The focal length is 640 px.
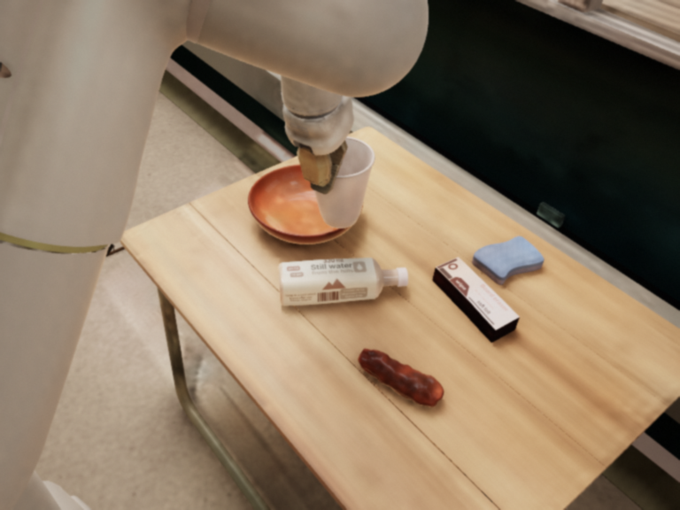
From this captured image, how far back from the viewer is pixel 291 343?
97.2 centimetres

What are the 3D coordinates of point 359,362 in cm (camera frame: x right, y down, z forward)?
(2.8, 15.7, 92.9)

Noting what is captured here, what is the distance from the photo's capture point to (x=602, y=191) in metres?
1.190

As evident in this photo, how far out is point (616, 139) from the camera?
1.121 metres

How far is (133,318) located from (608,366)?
110.5cm

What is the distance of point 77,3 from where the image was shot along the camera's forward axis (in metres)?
0.317

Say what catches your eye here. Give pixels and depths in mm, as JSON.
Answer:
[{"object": "white bottle", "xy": [299, 289], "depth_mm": 996}, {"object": "reddish brown bumpy bar", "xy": [431, 395], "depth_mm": 882}, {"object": "blue grey sponge", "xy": [505, 266], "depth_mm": 1081}]

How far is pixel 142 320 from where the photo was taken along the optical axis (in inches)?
61.95

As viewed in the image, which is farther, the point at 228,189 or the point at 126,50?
the point at 228,189

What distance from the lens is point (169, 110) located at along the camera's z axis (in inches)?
89.15

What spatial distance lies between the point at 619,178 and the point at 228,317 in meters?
0.735

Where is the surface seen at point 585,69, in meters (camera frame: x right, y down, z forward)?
(0.428, -0.323, 1.109)

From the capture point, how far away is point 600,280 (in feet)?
3.593

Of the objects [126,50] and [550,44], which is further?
[550,44]

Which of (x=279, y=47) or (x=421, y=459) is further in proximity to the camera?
(x=421, y=459)

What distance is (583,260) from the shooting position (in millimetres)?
1220

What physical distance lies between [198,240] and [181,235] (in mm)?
33

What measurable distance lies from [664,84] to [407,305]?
53.9 centimetres
